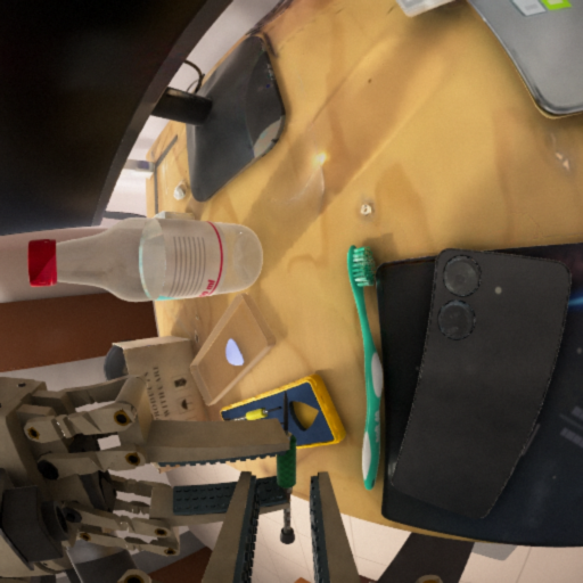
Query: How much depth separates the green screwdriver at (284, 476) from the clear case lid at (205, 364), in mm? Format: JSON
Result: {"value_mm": 236}
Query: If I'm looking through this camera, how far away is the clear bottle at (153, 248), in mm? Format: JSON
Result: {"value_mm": 179}
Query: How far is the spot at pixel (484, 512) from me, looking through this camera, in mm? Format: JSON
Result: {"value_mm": 120}
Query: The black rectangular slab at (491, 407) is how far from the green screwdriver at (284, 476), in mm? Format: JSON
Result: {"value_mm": 119}
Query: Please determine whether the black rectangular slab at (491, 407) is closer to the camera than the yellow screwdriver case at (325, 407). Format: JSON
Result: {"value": true}
